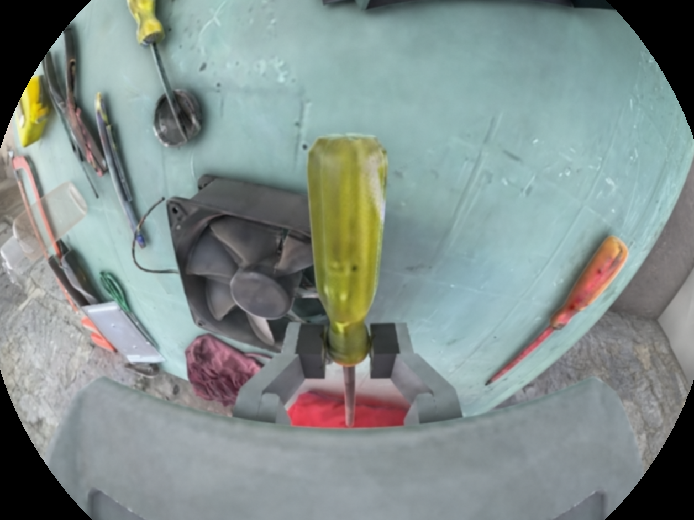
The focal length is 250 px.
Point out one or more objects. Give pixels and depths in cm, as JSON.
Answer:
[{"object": "maroon rag", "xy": [209, 376], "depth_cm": 26.7}, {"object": "grey metal cover plate", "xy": [126, 343], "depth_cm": 28.8}, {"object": "pliers", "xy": [98, 160], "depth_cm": 12.1}, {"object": "yellow screwdriver", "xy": [341, 187], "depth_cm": 5.0}, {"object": "clear bottle", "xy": [71, 203], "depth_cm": 13.4}, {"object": "black computer fan", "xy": [226, 295], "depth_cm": 16.8}]

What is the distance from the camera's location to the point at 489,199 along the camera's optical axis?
136 millimetres

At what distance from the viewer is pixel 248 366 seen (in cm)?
27.2

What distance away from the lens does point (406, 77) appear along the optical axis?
10.1cm

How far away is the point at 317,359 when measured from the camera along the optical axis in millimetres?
85

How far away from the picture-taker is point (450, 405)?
0.207 feet

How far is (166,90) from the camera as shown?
0.306 ft

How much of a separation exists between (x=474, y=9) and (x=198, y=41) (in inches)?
5.94

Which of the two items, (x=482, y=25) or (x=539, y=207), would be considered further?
(x=539, y=207)

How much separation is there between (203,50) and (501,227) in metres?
0.217

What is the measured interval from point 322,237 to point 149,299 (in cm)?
28.9

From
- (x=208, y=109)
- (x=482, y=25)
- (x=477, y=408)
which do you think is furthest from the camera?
(x=477, y=408)

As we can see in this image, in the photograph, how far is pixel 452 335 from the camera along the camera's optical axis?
0.720 ft

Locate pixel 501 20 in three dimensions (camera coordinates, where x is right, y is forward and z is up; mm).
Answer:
(81, 70, 126)

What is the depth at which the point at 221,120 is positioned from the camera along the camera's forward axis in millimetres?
119

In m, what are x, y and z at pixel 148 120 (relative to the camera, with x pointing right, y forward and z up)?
(-0.135, 0.115, 0.094)

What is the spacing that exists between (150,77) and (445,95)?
181 millimetres
